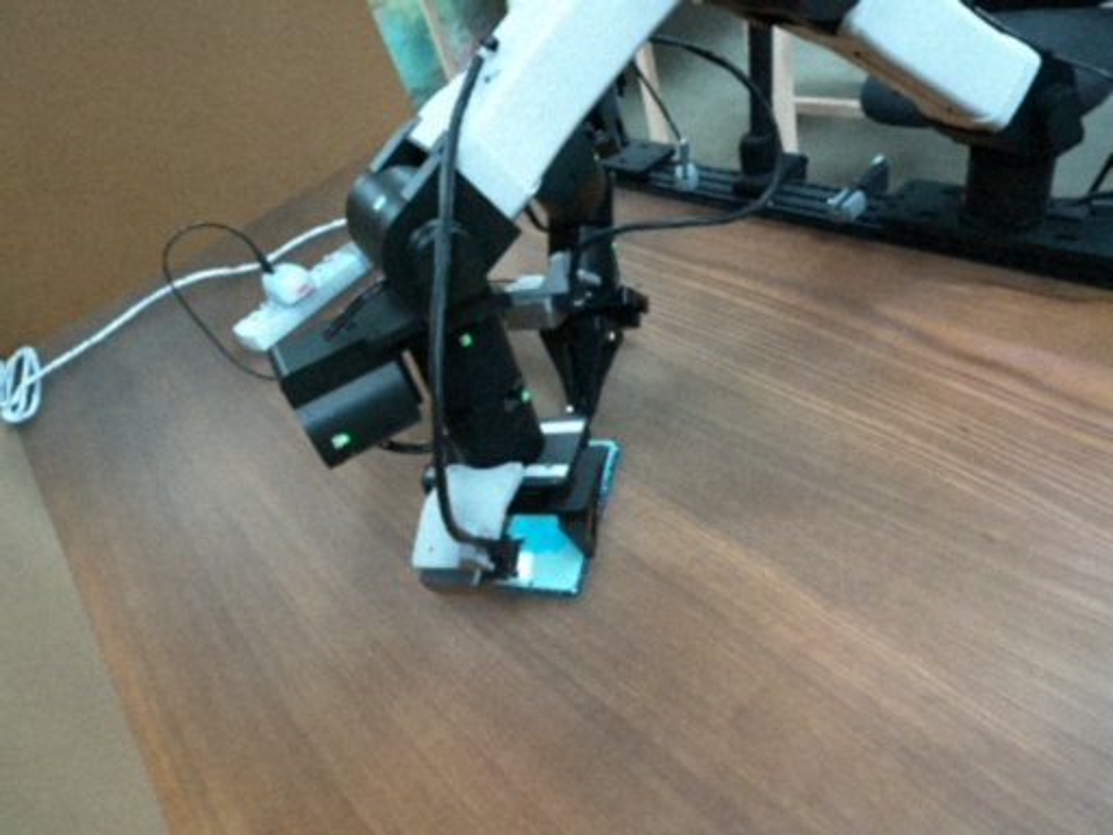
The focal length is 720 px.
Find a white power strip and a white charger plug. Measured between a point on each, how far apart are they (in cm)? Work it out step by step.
White power strip: at (264, 333), depth ≈ 87.2 cm
White charger plug: at (290, 279), depth ≈ 87.2 cm
Gap across the image ≈ 7.3 cm
Depth gap = 87.2 − 87.2 = 0.0 cm
Straight-line distance = √(gap across the image² + depth gap²) = √(7.3² + 0.0²) = 7.3 cm
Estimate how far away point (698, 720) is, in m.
0.41
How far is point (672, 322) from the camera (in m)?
0.69
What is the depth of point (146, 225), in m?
1.14
